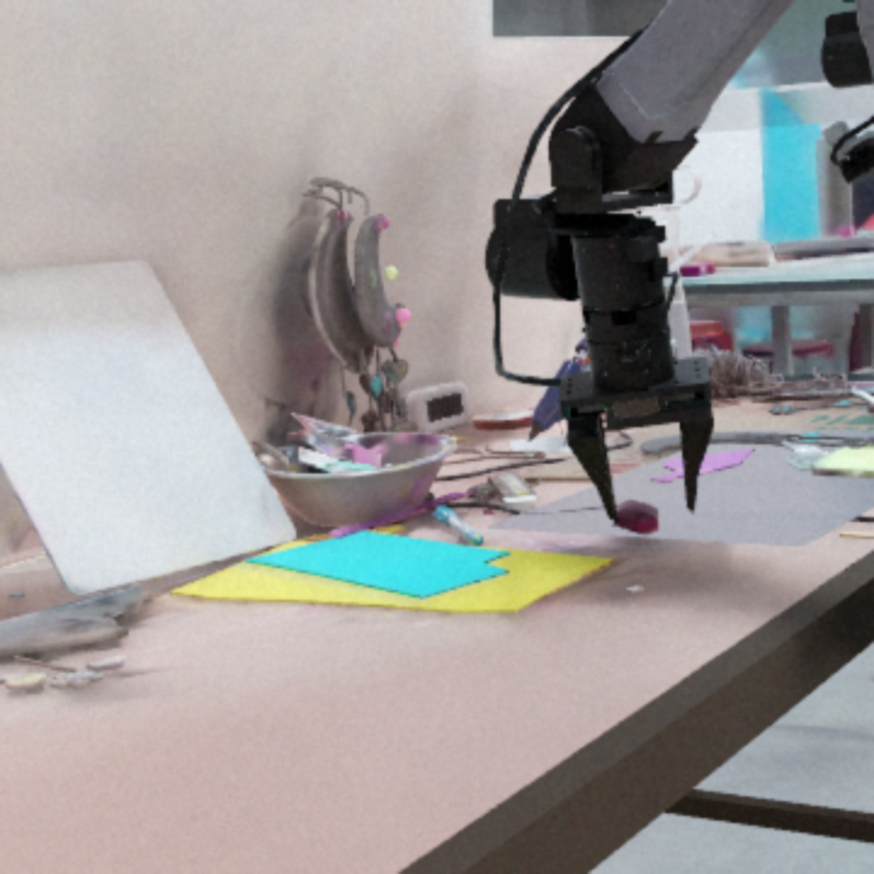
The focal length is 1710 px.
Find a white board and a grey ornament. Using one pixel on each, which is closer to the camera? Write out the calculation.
White board: pixel (81, 338), depth ≈ 125.8 cm
Grey ornament: pixel (59, 625), depth ≈ 106.7 cm
Comparison: 106.7 < 125.8
Closer to the camera: grey ornament
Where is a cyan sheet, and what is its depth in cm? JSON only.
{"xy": [353, 554], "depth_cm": 121.8}
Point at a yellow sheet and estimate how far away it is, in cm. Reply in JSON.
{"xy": [537, 569], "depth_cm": 113.7}
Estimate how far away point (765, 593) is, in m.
1.041
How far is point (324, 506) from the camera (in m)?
1.328
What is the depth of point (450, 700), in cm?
88.6
